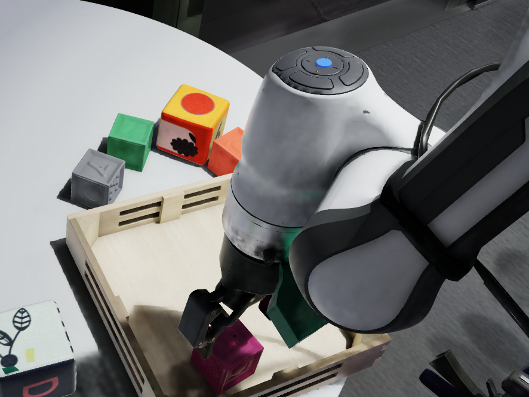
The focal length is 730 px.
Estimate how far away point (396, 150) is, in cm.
53.0
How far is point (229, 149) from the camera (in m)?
1.03
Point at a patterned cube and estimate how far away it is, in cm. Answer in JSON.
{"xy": [22, 362], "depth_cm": 72.0}
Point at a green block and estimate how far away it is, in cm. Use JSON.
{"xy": [134, 131], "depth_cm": 102.4}
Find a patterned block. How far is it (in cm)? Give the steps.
Position in the image: (200, 118)
Edge pixels: (179, 156), (204, 91)
Size in pixels = sqrt((204 - 179)**2 + (156 - 91)**2) = 70 px
Actual size ~ 10.2 cm
Distance = focal length * actual size / size in pixels = 730 * 10.2 / 70 = 106.4 cm
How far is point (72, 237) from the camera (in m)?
0.90
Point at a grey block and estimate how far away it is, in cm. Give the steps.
Position in the image: (91, 182)
Edge pixels: (87, 206), (106, 154)
Size in pixels = sqrt((106 - 87)**2 + (206 - 154)**2) = 55 px
Actual size ~ 7.4 cm
Distance = focal length * actual size / size in pixels = 730 * 7.4 / 55 = 98.2 cm
